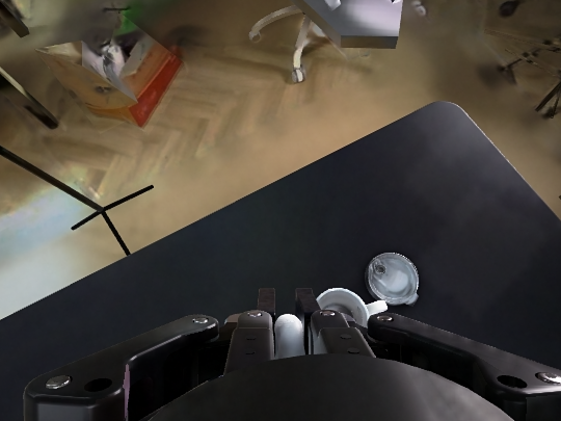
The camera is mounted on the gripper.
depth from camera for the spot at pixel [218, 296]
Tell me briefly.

Depth: 74.5 centimetres.

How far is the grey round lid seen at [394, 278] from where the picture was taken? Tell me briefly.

It's roughly 72.0 centimetres from the lens.

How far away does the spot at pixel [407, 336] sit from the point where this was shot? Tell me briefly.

Estimated at 12.3 centimetres.

